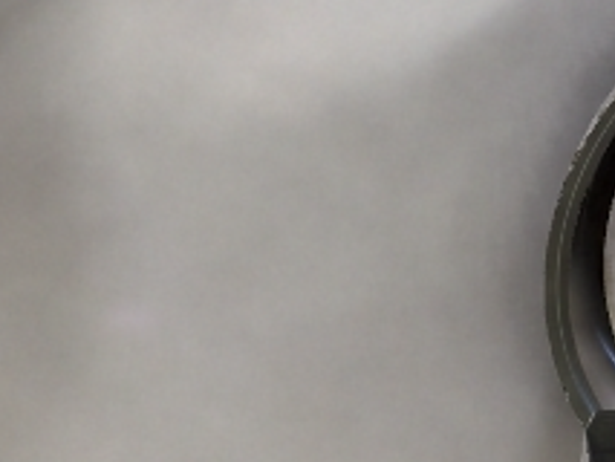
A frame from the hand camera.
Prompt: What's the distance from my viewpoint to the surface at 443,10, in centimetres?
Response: 24.5 centimetres.

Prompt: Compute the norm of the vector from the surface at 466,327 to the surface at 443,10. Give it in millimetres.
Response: 57 millimetres.

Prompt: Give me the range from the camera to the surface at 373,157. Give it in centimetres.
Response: 25.3 centimetres.

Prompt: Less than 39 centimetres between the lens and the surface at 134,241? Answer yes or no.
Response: Yes.

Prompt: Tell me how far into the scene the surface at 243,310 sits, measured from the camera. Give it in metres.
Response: 0.263 metres.

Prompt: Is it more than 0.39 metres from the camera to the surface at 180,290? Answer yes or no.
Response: No.

